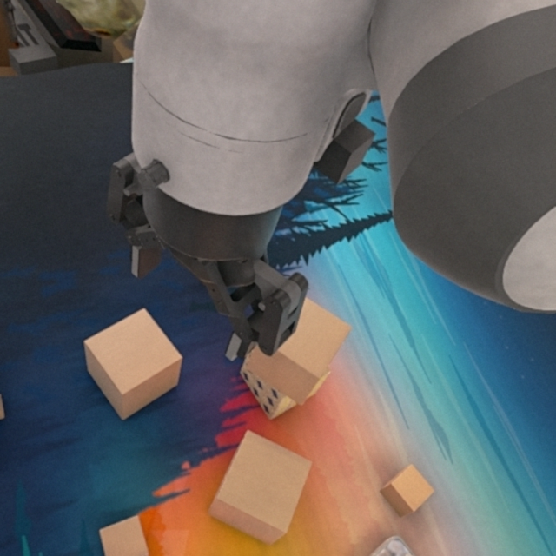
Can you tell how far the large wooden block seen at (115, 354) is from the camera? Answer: 18.5 inches.
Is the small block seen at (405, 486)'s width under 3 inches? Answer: Yes.
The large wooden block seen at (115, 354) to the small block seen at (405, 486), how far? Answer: 11.0 inches.
